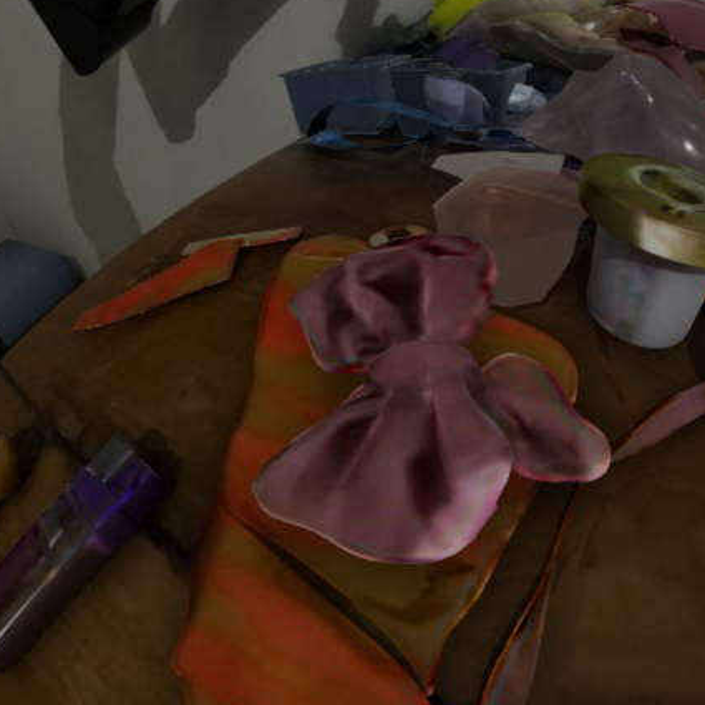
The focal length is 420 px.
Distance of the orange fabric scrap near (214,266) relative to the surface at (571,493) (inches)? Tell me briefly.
Roughly 6.1 in.
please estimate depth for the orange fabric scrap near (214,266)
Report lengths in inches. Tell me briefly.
Maybe 6.8 in.
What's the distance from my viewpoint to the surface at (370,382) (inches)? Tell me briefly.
3.5 in from the camera.
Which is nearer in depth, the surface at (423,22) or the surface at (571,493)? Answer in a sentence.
The closer one is the surface at (571,493).
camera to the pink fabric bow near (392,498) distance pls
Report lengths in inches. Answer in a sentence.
The pink fabric bow near (392,498) sits about 2.7 in away.
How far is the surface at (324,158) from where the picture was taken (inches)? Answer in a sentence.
It's 10.8 in away.
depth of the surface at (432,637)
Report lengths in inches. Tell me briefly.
2.6 in.
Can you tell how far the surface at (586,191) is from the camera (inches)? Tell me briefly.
Estimated at 3.9 in.
